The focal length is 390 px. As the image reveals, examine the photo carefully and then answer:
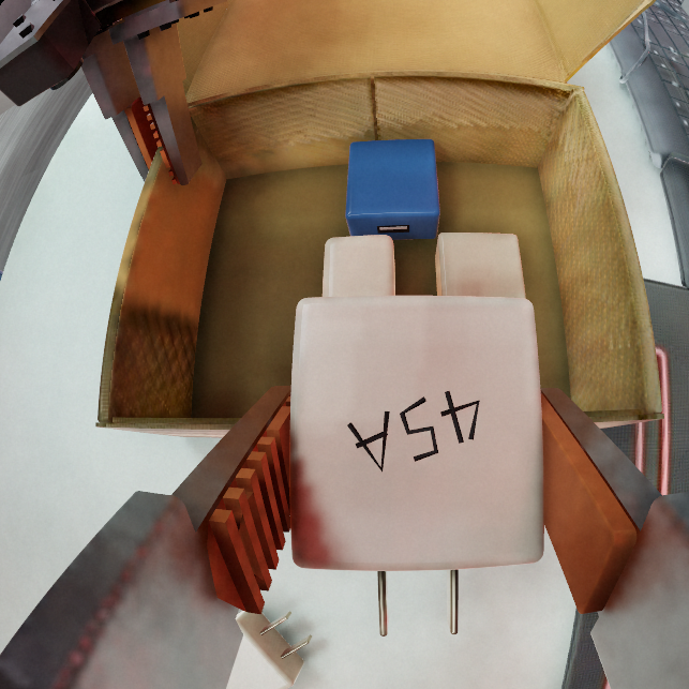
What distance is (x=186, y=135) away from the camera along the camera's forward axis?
134 millimetres

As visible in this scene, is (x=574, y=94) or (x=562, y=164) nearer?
(x=574, y=94)

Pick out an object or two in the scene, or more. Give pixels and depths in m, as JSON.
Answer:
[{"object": "blue plug adapter", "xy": [412, 201], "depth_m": 0.147}]

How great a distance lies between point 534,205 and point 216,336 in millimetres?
156

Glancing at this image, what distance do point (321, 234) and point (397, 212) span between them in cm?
4.0

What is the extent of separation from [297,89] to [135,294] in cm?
9.8

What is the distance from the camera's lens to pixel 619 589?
29 millimetres

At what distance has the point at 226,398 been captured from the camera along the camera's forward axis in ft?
0.53

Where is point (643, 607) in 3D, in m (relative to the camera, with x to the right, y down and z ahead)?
(0.028, 0.026, 0.024)

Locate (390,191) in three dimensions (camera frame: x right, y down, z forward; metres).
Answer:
(0.016, -0.062, 0.149)

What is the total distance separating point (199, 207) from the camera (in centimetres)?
16.7

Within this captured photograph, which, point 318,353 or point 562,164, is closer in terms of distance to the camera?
point 318,353

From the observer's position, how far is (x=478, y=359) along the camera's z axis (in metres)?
0.06

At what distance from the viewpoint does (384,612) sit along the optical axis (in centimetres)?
5.6

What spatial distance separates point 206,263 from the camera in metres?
0.18

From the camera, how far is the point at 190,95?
143mm

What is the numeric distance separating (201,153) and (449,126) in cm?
11.1

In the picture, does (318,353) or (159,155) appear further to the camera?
(159,155)
